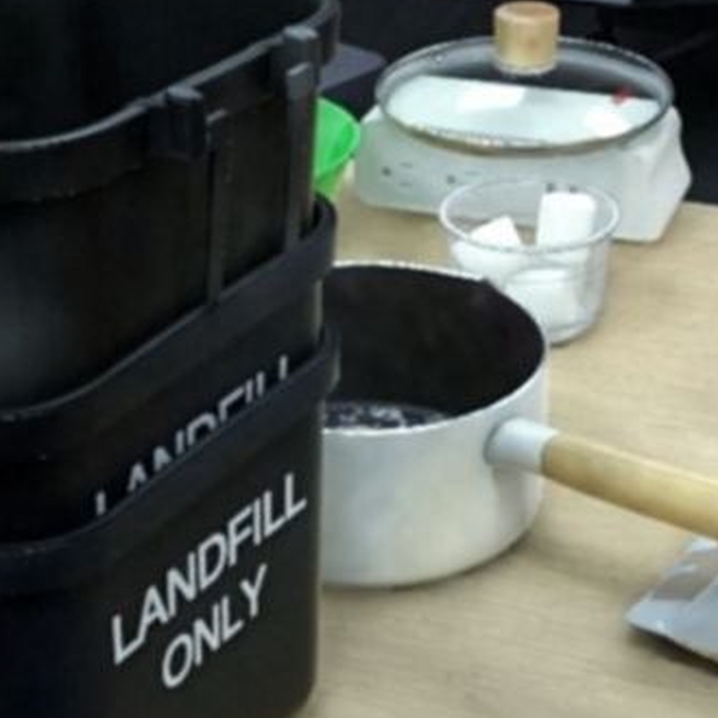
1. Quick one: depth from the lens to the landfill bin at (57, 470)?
63.5 centimeters
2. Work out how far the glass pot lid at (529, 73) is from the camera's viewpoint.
122.0 centimeters
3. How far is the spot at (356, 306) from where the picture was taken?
102.4 centimeters
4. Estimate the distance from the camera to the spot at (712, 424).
103.8 centimeters
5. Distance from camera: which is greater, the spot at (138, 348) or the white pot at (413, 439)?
the white pot at (413, 439)
